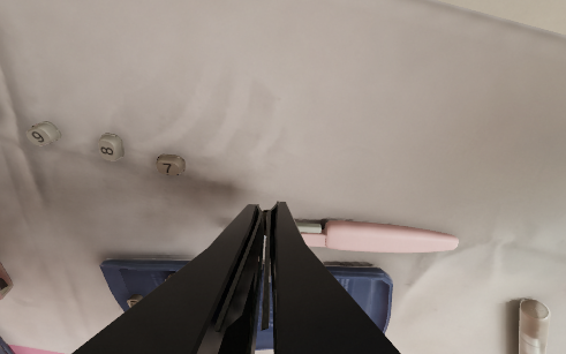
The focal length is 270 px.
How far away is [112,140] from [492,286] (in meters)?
0.199

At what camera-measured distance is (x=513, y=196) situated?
0.115m

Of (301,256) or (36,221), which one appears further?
(36,221)

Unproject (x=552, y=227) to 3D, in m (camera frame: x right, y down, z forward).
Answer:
(0.122, 0.022, 0.123)

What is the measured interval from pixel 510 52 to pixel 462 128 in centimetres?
2.7

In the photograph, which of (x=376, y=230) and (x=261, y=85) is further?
(x=376, y=230)

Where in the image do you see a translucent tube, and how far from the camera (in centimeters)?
(540,322), 14.5 centimeters

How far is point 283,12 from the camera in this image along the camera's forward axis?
81 mm

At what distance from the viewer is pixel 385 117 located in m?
0.098

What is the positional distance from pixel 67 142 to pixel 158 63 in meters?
0.056

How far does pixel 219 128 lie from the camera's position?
0.106 metres

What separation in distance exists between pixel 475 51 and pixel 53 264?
22.8 centimetres

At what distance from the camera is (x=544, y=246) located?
129 mm

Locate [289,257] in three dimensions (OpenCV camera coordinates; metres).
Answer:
(0.002, 0.017, 0.062)

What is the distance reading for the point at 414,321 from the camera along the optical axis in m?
0.174

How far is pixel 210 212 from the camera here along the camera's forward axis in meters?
0.133

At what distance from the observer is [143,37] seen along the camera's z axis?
0.088m

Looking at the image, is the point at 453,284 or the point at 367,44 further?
the point at 453,284
